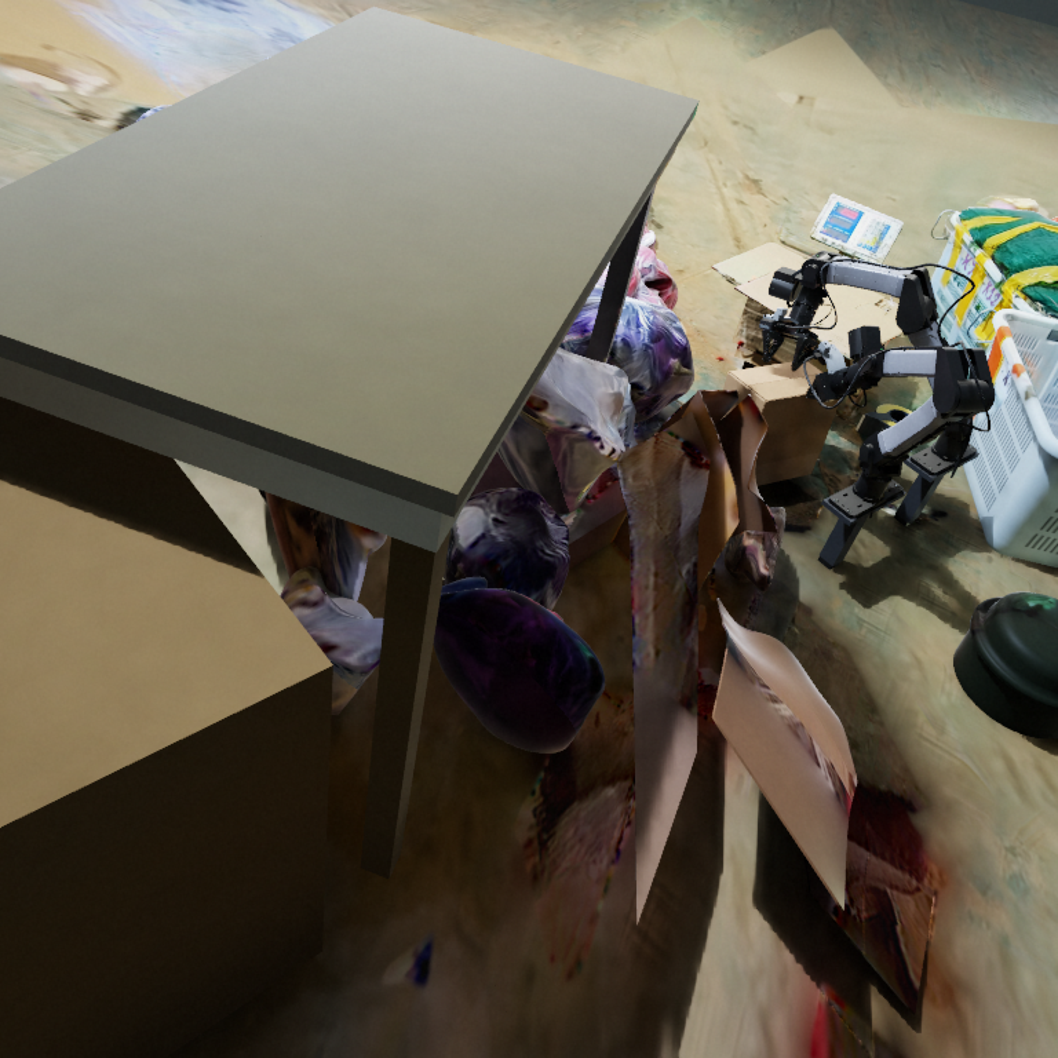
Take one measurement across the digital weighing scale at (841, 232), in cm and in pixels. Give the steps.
Actual size ≈ 23.7 cm
Edges: (818, 216), (891, 246)
Size in pixels = √((891 - 818)² + (246 - 216)²) = 79 px
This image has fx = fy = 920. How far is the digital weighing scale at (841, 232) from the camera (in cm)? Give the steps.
Depth = focal length × actual size / size in pixels = 920 × 23.7 / 79 = 276.0 cm
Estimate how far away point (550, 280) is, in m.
1.215
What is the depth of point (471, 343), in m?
1.074
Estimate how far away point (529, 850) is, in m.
1.560
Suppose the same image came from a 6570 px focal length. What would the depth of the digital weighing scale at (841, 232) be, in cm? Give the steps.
Depth = focal length × actual size / size in pixels = 6570 × 23.7 / 79 = 1971.0 cm
